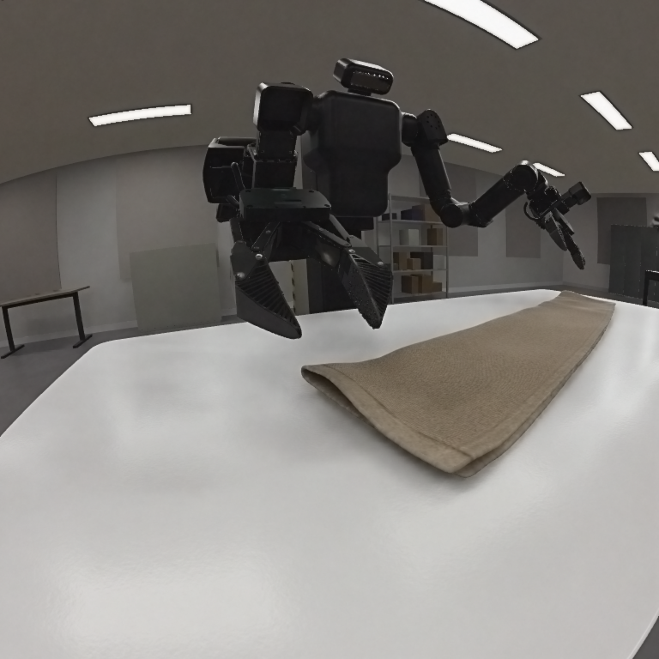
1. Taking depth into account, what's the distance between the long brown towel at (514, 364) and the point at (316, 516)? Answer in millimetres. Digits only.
232
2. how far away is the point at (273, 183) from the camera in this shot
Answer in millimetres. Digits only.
297
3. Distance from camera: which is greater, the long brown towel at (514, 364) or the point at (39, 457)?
long brown towel at (514, 364)
